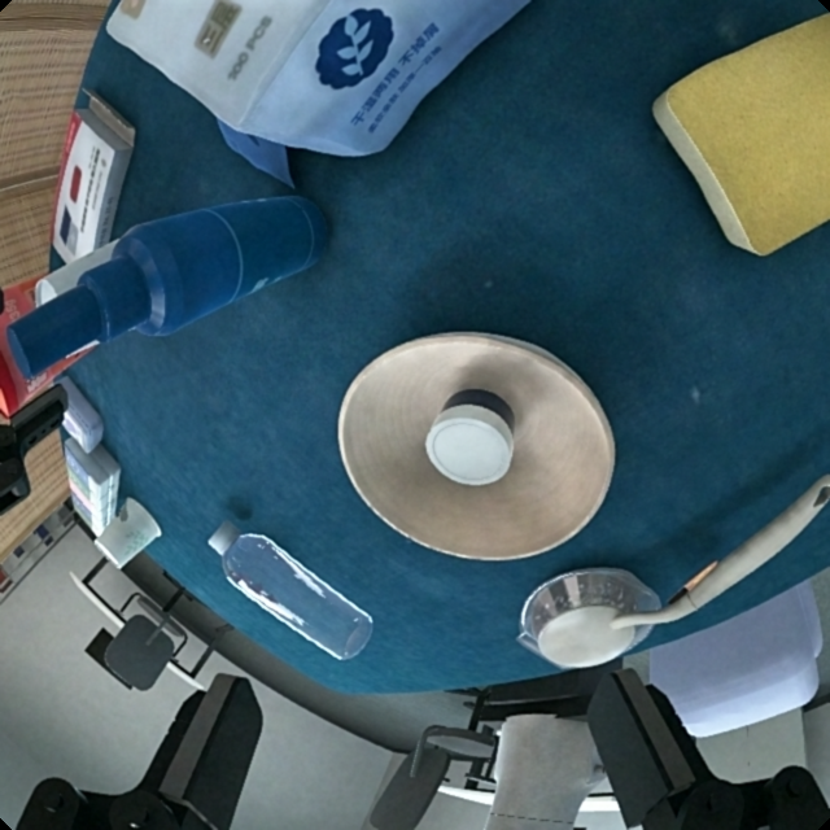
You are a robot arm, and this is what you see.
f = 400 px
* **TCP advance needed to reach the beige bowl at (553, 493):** 10.9 centimeters
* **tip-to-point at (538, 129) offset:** 4.8 centimeters right, 17.1 centimeters up and 8.6 centimeters forward
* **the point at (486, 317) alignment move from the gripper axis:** 3.1 centimeters right and 9.1 centimeters up
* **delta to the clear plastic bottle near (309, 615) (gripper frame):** 10.0 centimeters left, 16.6 centimeters down and 21.3 centimeters forward
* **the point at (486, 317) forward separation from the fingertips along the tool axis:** 12.2 centimeters
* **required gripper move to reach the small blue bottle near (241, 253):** 6.7 centimeters left, 11.5 centimeters up and 7.4 centimeters forward
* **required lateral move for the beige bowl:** right
